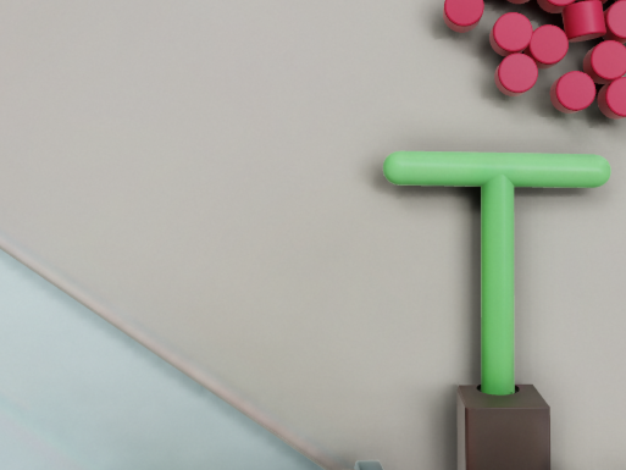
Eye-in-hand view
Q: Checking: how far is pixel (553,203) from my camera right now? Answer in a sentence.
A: Pixel (553,203) appears at a camera distance of 100mm.
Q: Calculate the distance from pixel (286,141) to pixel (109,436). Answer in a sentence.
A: distance from pixel (286,141) to pixel (109,436) is roughly 65mm
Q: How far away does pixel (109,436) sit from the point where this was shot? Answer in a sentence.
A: The distance from the camera to pixel (109,436) is 132mm.
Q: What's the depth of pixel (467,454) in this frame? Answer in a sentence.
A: Measured from the camera, pixel (467,454) is 92mm away.
